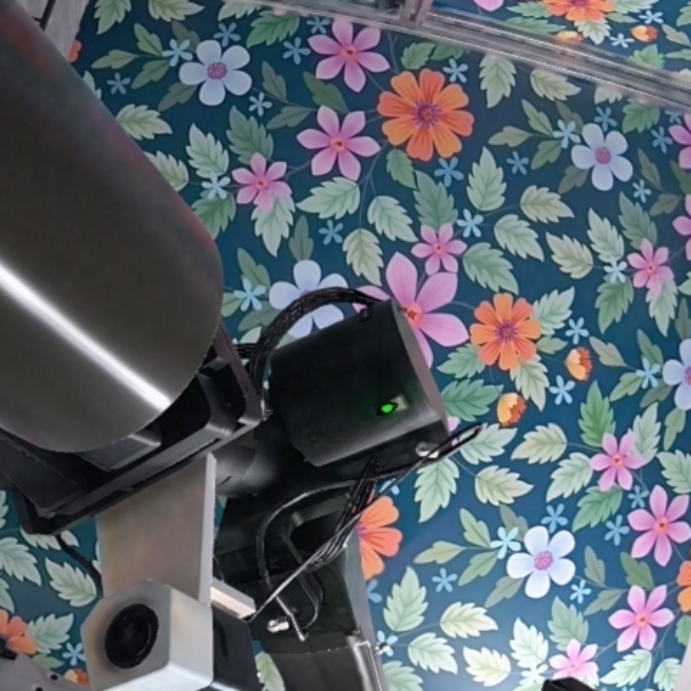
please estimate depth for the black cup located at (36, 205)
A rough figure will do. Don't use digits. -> twelve centimetres
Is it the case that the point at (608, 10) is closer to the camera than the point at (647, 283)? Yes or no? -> yes
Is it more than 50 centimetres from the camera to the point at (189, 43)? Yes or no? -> yes
